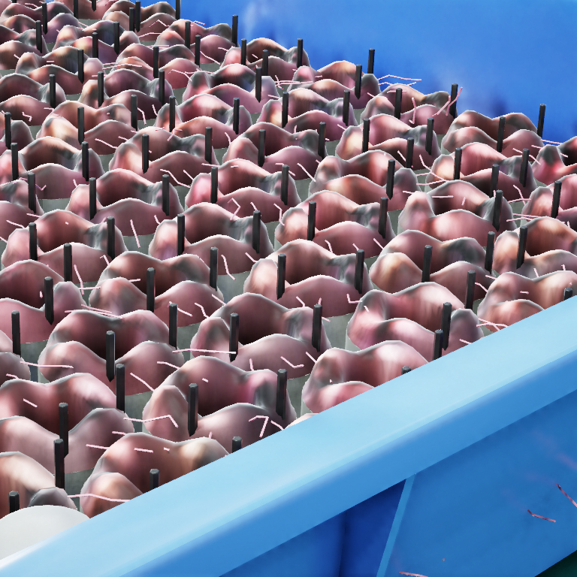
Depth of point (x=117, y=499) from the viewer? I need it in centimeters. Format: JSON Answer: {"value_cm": 32.4}
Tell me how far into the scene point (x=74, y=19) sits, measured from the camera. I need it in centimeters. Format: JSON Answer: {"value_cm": 63.9}
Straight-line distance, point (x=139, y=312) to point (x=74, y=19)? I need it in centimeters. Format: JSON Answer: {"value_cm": 27.1}
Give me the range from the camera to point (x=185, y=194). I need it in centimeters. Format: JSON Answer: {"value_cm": 50.0}
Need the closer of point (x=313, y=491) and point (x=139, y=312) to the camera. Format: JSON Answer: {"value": "point (x=313, y=491)"}
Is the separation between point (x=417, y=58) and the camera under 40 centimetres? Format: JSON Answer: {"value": false}
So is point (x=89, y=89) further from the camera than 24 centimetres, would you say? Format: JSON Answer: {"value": true}
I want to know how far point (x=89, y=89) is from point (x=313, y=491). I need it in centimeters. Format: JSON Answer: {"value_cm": 33.4}
